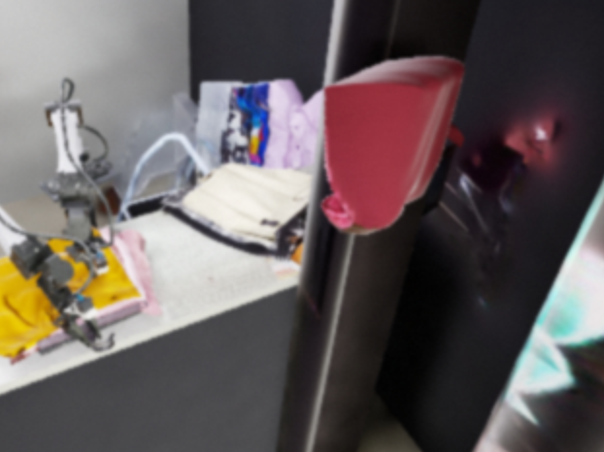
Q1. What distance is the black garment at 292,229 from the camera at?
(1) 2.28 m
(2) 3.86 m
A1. 1

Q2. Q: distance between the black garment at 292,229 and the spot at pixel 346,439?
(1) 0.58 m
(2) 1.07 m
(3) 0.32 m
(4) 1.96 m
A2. 2

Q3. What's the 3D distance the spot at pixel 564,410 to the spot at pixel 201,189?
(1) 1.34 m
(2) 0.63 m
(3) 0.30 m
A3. 1

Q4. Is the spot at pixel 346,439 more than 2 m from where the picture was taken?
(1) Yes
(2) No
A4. 1

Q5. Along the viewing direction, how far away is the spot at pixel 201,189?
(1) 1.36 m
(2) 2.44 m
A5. 2

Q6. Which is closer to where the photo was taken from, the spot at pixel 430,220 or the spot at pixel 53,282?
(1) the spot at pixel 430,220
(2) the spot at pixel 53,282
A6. 2

